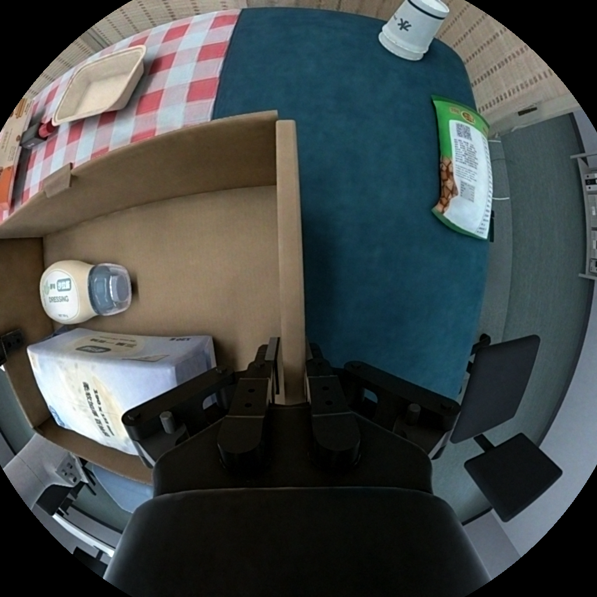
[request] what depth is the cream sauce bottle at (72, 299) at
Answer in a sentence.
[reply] The estimated depth of the cream sauce bottle at (72, 299) from the camera is 0.161 metres.
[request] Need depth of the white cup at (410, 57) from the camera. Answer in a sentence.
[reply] The distance between the camera and the white cup at (410, 57) comes out to 0.188 metres.
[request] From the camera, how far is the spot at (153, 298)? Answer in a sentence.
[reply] The distance between the camera and the spot at (153, 298) comes out to 0.204 metres.
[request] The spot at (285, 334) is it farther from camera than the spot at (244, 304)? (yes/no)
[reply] no
